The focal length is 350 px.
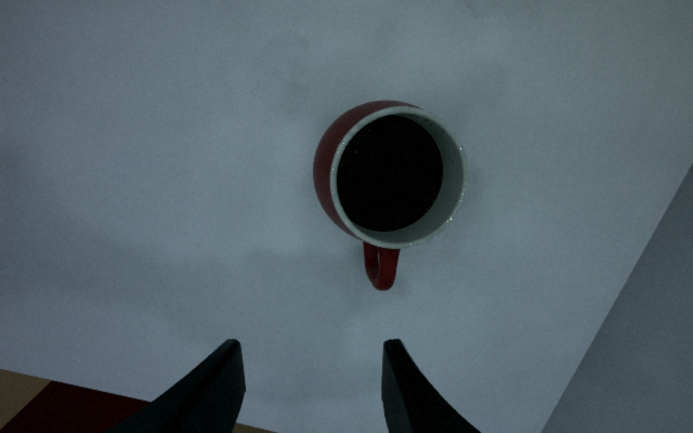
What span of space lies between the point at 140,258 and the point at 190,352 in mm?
86

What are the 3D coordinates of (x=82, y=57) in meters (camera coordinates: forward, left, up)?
(0.230, 0.174, 0.105)

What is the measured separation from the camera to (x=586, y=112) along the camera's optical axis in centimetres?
28.3

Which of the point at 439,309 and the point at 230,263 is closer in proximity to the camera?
the point at 230,263

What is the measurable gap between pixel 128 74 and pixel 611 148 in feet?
1.234

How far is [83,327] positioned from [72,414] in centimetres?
74.2

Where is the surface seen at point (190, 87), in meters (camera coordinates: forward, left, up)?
(0.242, 0.109, 0.090)

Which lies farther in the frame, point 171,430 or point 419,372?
point 419,372

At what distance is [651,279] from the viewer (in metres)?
0.327

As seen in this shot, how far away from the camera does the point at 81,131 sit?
239mm

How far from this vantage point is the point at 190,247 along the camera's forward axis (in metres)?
0.265

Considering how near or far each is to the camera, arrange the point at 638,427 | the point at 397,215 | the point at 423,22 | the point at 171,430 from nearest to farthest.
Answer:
the point at 171,430
the point at 397,215
the point at 423,22
the point at 638,427

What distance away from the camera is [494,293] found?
12.10 inches

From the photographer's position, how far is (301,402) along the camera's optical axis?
30.6 cm

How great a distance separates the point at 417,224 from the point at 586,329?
0.771ft

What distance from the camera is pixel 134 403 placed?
0.866 meters

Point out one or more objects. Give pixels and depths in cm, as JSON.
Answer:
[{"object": "red cup", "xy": [389, 183], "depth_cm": 21.8}]

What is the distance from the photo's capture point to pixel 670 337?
0.296 meters
